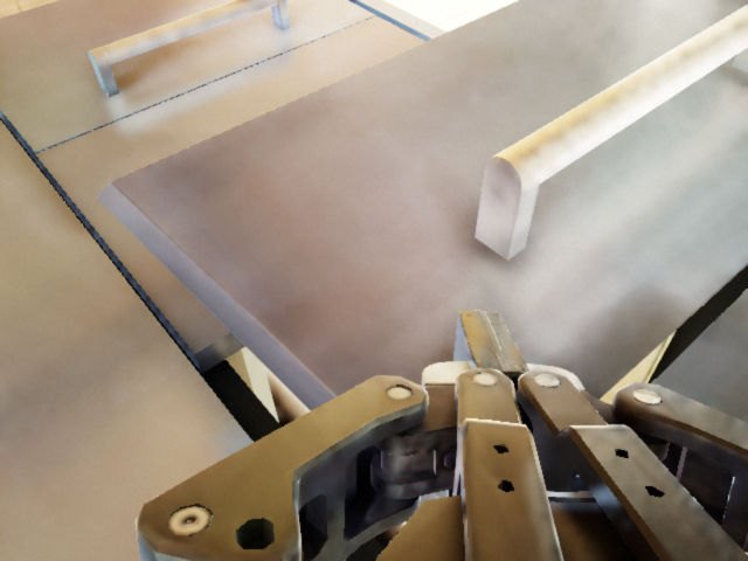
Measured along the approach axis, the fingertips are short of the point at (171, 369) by 116 mm.
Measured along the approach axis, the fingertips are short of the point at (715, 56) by 70 mm.
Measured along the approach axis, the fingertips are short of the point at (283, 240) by 46 mm.
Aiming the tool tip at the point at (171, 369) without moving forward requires 125 mm left and 69 mm down.
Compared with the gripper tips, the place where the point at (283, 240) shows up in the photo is higher.
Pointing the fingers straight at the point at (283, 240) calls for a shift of 58 mm left and 17 mm up.
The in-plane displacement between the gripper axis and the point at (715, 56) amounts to 91 mm right and 76 mm up.
